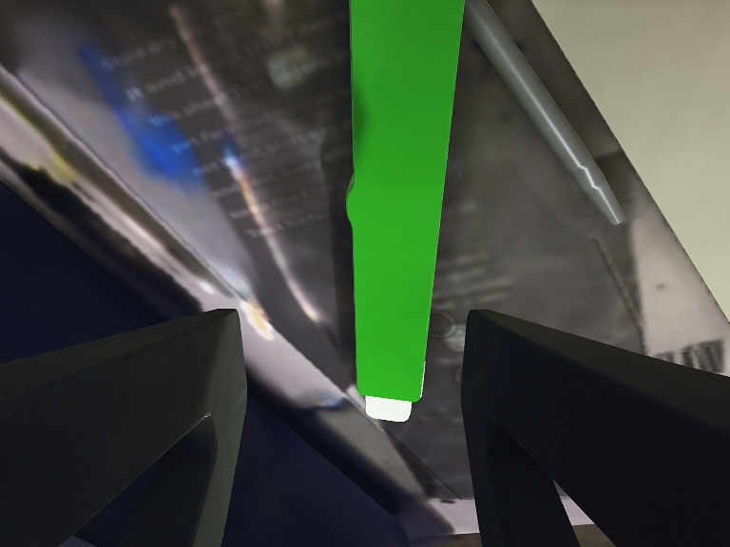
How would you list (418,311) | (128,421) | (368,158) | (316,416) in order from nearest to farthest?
1. (128,421)
2. (368,158)
3. (418,311)
4. (316,416)

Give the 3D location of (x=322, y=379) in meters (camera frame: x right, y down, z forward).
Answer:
(-0.012, 0.029, 0.147)

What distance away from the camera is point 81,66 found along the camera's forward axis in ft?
0.31

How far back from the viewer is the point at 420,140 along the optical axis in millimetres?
85

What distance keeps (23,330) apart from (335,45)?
74mm

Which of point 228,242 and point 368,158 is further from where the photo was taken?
point 228,242

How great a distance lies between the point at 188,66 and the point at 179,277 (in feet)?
0.17

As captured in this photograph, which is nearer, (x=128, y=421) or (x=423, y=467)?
(x=128, y=421)

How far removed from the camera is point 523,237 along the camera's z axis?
109 millimetres

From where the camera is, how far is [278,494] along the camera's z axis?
0.13 meters

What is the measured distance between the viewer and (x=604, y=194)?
9.5 centimetres

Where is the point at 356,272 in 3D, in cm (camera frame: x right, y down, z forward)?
(-0.2, 0.0, 10.7)

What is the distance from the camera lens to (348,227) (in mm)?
112

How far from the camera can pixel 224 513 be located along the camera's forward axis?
6.1 centimetres

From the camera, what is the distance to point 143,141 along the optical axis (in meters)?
0.10

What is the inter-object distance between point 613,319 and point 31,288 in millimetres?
121
